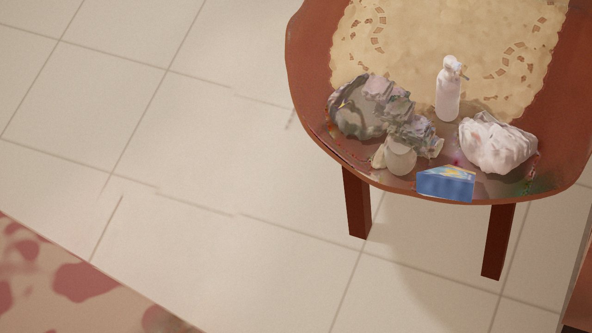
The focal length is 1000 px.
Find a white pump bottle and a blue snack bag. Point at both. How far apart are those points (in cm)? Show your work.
White pump bottle: at (453, 84), depth ≈ 180.4 cm
Blue snack bag: at (431, 182), depth ≈ 171.2 cm
Gap in the image plane ≈ 18.3 cm
Depth gap = 180.4 - 171.2 = 9.2 cm
Distance = sqrt(gap in the image plane^2 + depth gap^2) = sqrt(18.3^2 + 9.2^2) = 20.5 cm
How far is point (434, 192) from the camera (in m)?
1.71
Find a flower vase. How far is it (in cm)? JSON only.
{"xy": [401, 148], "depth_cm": 179.5}
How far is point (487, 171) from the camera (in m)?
1.81
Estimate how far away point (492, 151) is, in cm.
179.1
